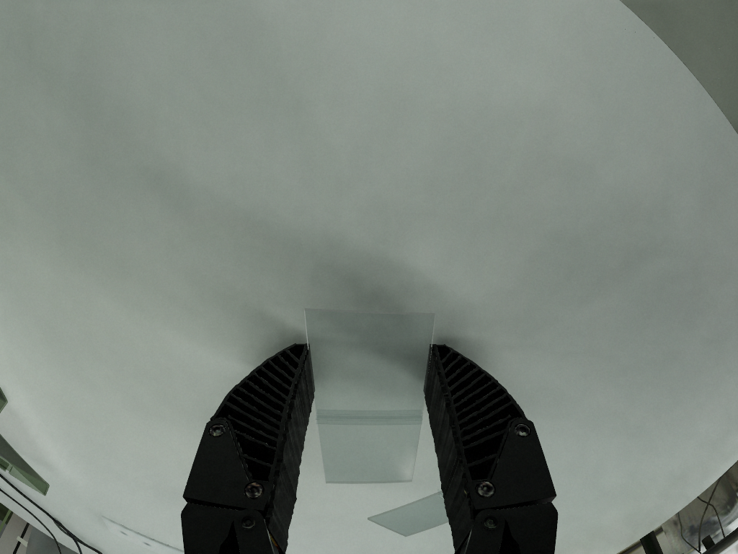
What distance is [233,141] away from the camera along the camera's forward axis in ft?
0.344

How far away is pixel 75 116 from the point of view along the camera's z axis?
96 millimetres

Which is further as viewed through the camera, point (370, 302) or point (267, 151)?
point (370, 302)

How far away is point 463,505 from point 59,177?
0.611ft

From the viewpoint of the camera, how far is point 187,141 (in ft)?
0.342

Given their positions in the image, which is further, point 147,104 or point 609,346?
point 609,346

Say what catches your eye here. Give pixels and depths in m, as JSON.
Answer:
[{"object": "long clear divider", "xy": [388, 409], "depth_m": 0.147}]

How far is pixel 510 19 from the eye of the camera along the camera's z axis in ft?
0.280

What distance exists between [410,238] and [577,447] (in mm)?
180

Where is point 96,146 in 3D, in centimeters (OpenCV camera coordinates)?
(-10.2, -4.9, 10.3)

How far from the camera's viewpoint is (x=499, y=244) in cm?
12.1

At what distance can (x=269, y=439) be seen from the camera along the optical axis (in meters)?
0.097

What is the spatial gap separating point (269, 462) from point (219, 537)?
0.110ft

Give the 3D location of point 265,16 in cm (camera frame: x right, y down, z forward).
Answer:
(-3.1, -7.9, 8.6)

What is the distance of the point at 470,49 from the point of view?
0.091m

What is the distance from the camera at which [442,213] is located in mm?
116

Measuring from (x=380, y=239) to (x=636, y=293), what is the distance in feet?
0.386

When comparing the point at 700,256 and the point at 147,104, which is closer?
the point at 147,104
